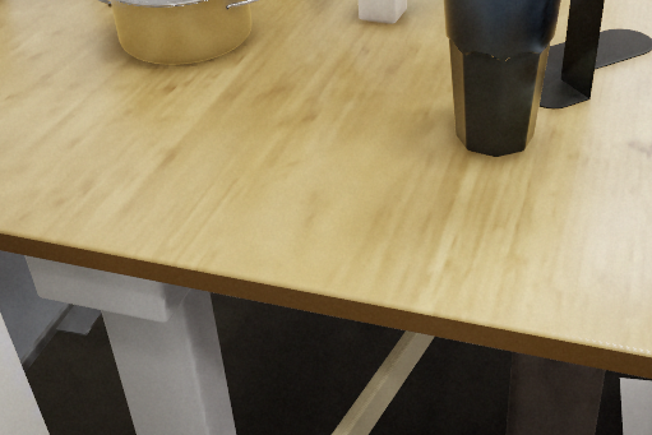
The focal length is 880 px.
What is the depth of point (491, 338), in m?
0.470
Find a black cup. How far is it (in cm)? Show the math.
Location: (490, 28)
Endpoints: (449, 45), (549, 45)
Span in pixels = 549 - 449 = 100 px
Real span ≈ 6.5 cm
Depth = focal length × real span / span in pixels = 880 × 6.5 / 100 = 57.2 cm
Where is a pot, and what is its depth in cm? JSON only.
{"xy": [218, 31], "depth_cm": 71.3}
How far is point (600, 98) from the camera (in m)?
0.650
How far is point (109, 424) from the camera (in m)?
1.470
